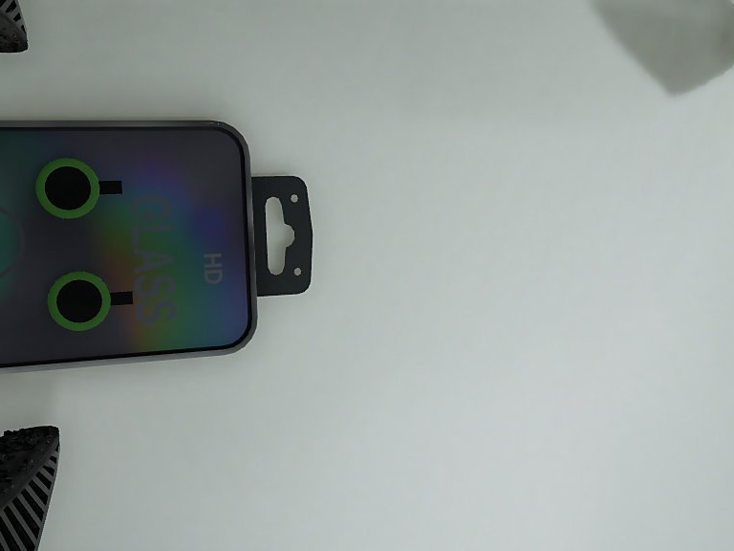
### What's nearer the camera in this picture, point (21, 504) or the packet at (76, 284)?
point (21, 504)

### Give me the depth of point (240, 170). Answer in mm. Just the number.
214

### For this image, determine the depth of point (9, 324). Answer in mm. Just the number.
199

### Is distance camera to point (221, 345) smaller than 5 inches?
No

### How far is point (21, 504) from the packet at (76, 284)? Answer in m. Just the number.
0.055

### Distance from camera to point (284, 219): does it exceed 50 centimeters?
No

